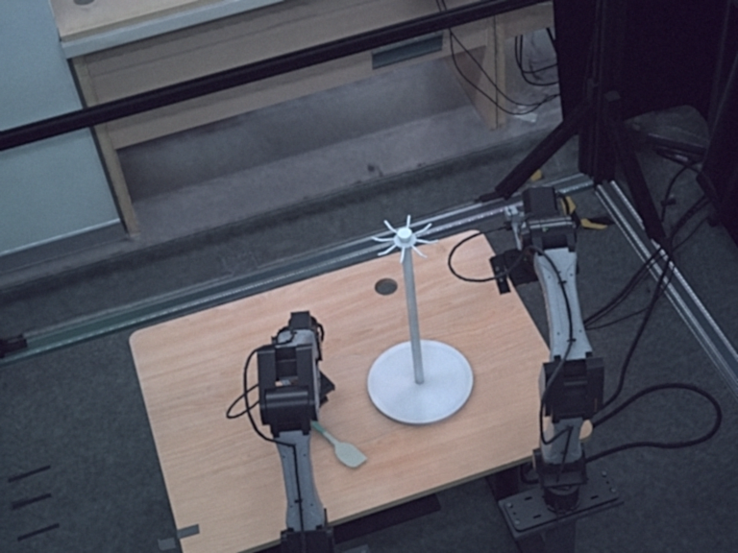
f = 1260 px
Query: which is deeper the point at x=618, y=233 or the white hook stand at x=411, y=370
Reply in plain English.
Result: I'd go with the point at x=618, y=233.
Query: the teal spatula at x=346, y=450 further than 5.1 m from cam
(Y/N)
Result: N
Query: Which is nearer in depth, the point at x=251, y=35 or the point at x=460, y=434? Reply in plain English.
Result: That would be the point at x=460, y=434.
Query: Work out how far the point at x=266, y=370 is from the camera's viewpoint. Measure in meters. No need to be exact. Reply in plain English.
Result: 2.0 m, roughly.
Query: How long would a straight line from the teal spatula at x=346, y=450 to the point at x=680, y=175 be, in meters? No need to be exact. Reply in plain English.
Result: Straight line: 1.7 m.
Query: Judge whether the point at x=175, y=206 lies more than 2.5 m away from the camera. (Y/N)
Result: Y
Query: How far away from the viewer does the point at x=680, y=175 sit, in meters? No need to be exact. Reply in plain English.
Result: Depth: 3.7 m.
